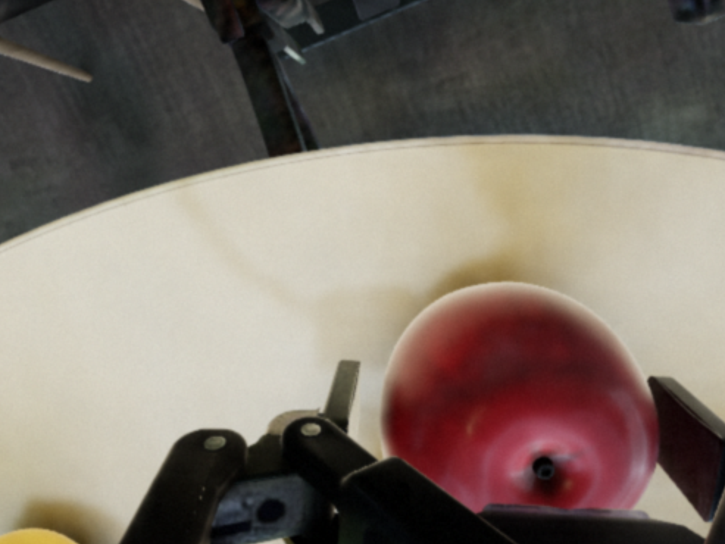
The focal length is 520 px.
pixel (231, 184) depth ... 18.1 centimetres
Euclidean distance pixel (40, 330) to pixel (358, 366) ... 12.8 centimetres
camera-to-pixel (193, 391) distance ... 20.3 centimetres
3D distance between pixel (472, 410) and pixel (231, 184) ... 11.4 centimetres
depth to pixel (40, 330) ... 20.1 centimetres
pixel (233, 18) distance to camera ... 22.6 centimetres
distance from camera to pixel (205, 522) ... 8.7 centimetres
